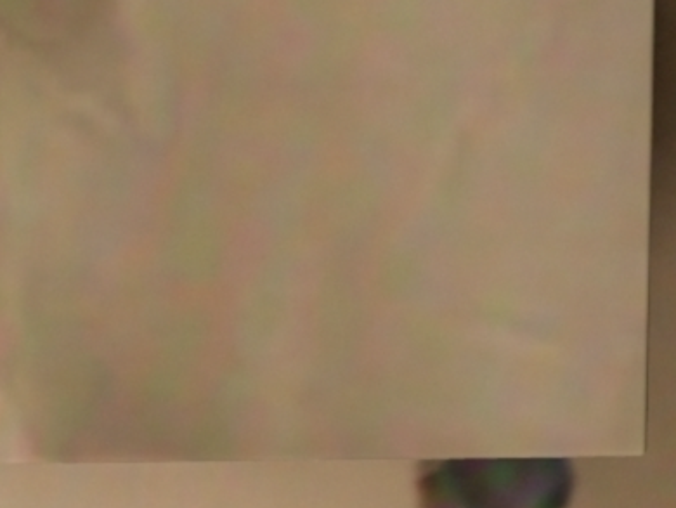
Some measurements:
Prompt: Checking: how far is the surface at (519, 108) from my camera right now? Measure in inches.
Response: Approx. 4.5 in

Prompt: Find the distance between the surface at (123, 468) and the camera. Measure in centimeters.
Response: Approx. 17.8 cm

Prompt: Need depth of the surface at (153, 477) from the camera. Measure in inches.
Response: Approx. 7.0 in

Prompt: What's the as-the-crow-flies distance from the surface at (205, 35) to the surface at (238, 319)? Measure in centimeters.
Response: Approx. 2.5 cm

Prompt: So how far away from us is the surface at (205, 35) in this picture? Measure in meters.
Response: Approx. 0.113 m

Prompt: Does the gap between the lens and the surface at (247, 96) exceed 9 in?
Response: No

